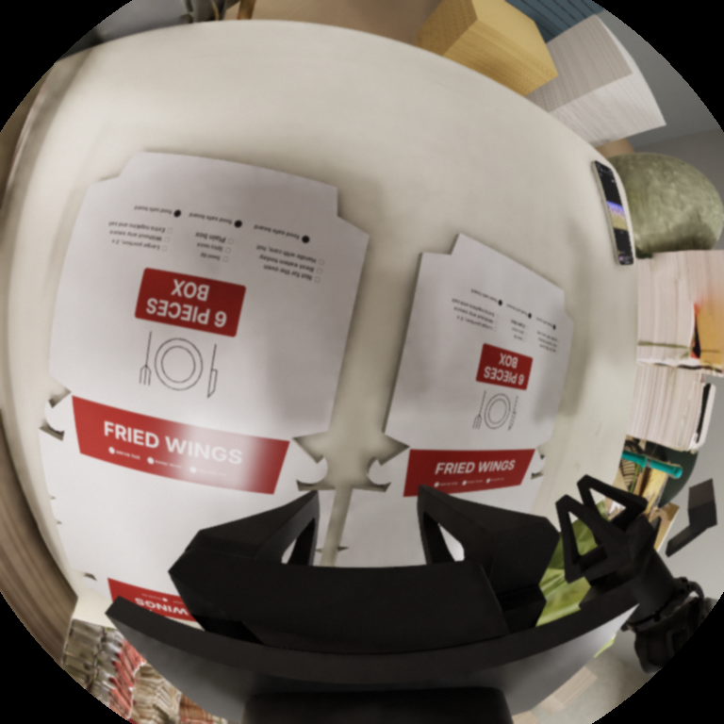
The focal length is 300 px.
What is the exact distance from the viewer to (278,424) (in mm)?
176

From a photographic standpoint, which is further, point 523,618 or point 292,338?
point 292,338

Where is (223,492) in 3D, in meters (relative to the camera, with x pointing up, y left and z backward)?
(-0.087, 0.092, -0.169)

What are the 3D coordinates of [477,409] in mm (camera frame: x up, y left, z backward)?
(-39, -94, -226)

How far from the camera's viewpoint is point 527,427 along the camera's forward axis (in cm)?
25.2

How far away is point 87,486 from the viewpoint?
0.13 m

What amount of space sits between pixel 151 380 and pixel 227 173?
13.5 cm

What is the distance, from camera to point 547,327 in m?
0.24

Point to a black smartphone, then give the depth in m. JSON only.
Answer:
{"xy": [621, 232], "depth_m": 0.293}

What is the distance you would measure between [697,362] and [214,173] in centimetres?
122.8

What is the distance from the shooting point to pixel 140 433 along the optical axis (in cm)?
14.7

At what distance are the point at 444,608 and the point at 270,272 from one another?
0.17 meters

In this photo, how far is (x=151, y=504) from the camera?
152 millimetres

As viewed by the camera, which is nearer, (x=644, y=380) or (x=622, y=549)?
(x=622, y=549)

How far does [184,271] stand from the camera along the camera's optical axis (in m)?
0.15

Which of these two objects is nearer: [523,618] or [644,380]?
[523,618]

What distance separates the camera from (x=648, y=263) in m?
0.64

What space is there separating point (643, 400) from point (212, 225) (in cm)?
133.2
